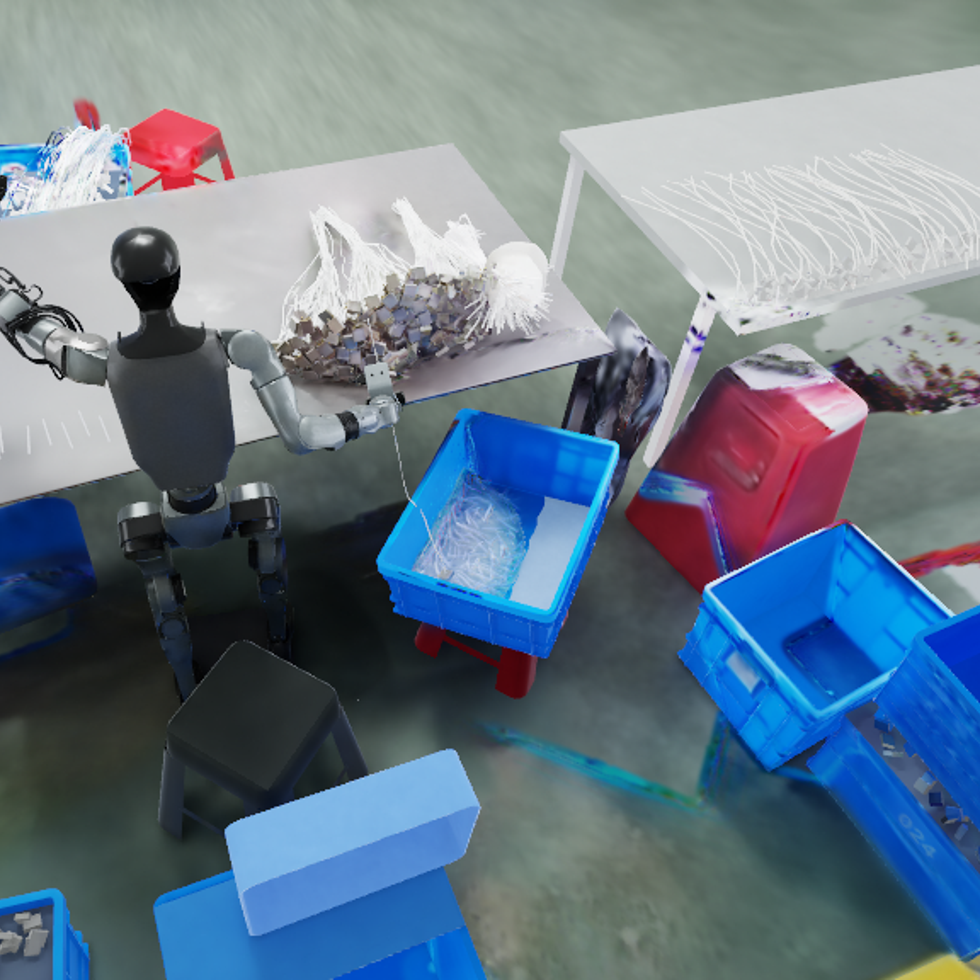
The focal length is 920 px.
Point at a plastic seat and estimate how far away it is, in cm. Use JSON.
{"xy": [252, 703], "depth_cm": 190.4}
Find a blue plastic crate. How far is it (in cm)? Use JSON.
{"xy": [516, 455], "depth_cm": 237.3}
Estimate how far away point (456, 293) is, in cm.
207.6
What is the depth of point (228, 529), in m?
1.870
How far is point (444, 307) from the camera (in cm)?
208.7
